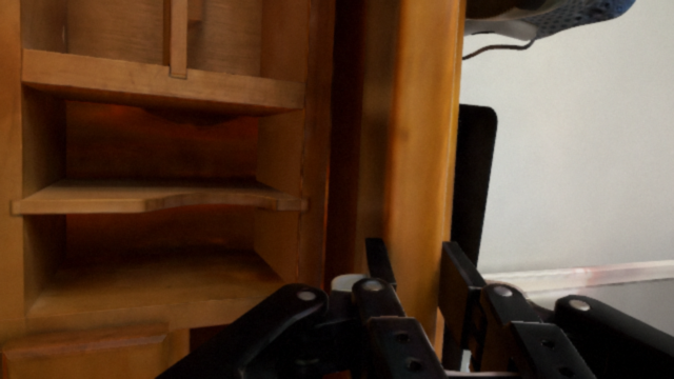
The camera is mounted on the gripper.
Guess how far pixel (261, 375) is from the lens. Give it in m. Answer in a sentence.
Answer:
The depth of pixel (261, 375) is 0.09 m.
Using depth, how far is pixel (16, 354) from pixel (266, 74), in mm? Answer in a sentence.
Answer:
Measured point to point, pixel (16, 354) and pixel (266, 74) are 266 mm apart.
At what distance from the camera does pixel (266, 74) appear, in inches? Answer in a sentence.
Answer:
The camera sees pixel (266, 74) at a depth of 15 in.
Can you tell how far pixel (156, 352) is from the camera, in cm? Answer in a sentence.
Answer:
The distance between the lens and pixel (156, 352) is 26 cm.
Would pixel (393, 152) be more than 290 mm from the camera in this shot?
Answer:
Nope
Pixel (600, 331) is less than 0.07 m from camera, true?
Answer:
Nope
